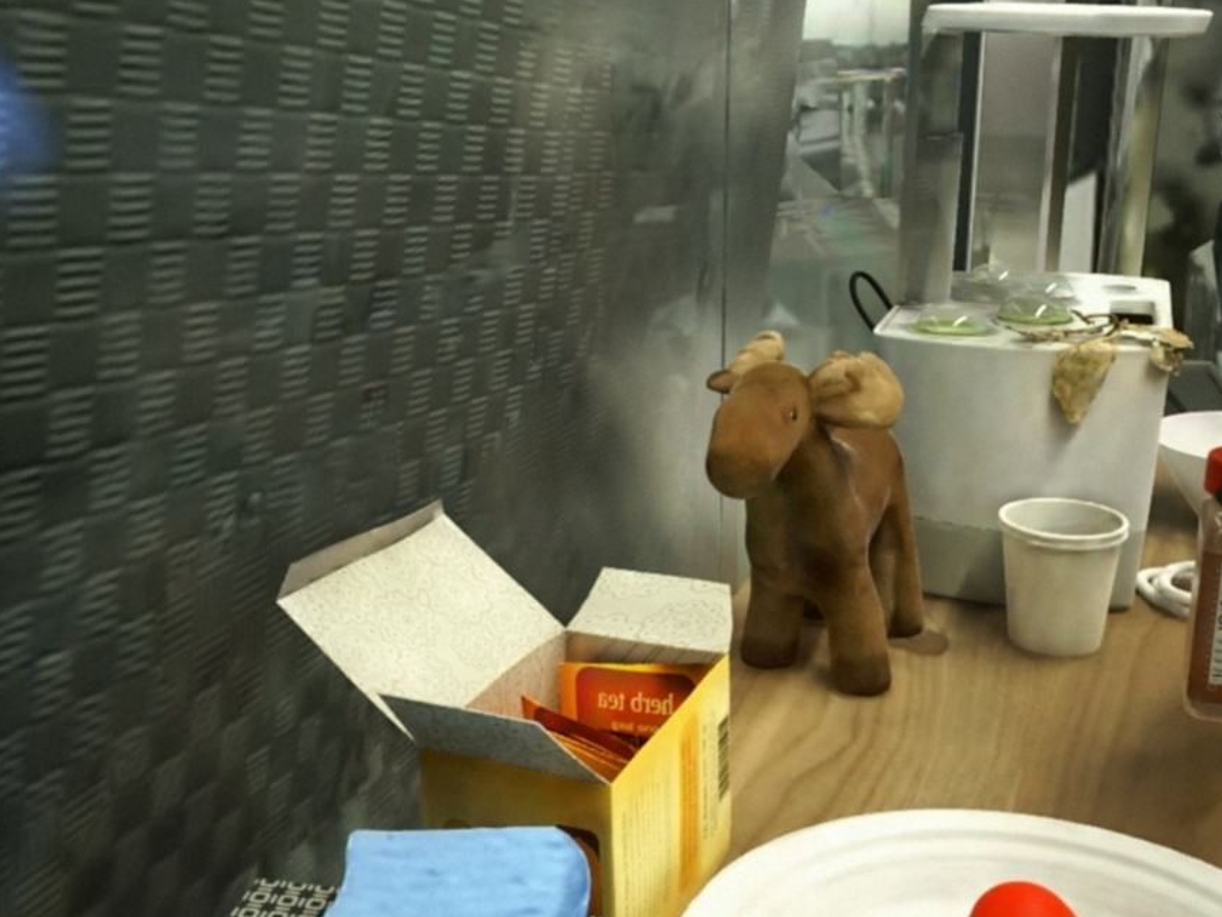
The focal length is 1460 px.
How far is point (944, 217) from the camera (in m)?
0.845
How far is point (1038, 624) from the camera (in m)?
0.721
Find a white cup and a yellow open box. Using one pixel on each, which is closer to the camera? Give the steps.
White cup: at (1055, 620), depth ≈ 71.5 cm
Yellow open box: at (426, 646), depth ≈ 51.6 cm
Comparison: 51.6 < 71.5
Answer: yellow open box
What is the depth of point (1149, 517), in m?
0.926
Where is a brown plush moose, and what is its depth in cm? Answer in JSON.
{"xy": [862, 556], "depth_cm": 67.3}
